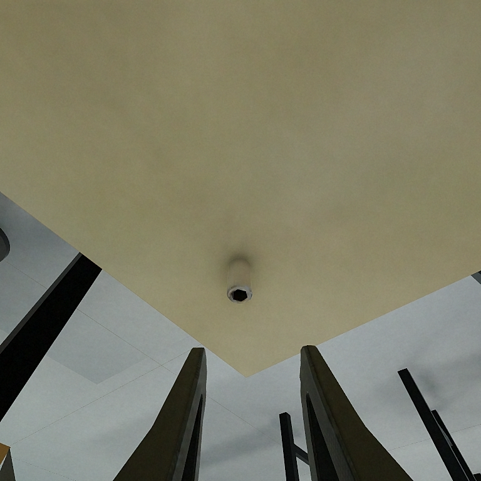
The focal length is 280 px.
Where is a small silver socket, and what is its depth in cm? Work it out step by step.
Location: (243, 285)
Opposite edges: (227, 280), (251, 280)
Apparent span = 251 - 227 = 24 px
Real span ≈ 1.2 cm
Depth = focal length * real span / apparent span = 280 * 1.2 / 24 = 14.0 cm
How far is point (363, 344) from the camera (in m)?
1.320
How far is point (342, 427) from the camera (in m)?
0.073
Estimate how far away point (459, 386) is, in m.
1.504
